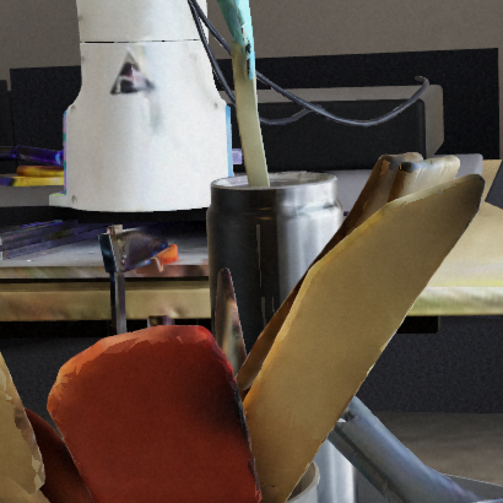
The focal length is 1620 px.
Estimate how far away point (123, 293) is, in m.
1.255
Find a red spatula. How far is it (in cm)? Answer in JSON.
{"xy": [120, 411], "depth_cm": 47.4}
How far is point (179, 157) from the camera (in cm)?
137.1
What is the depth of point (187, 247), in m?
1.399
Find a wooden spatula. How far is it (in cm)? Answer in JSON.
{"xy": [292, 398], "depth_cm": 50.6}
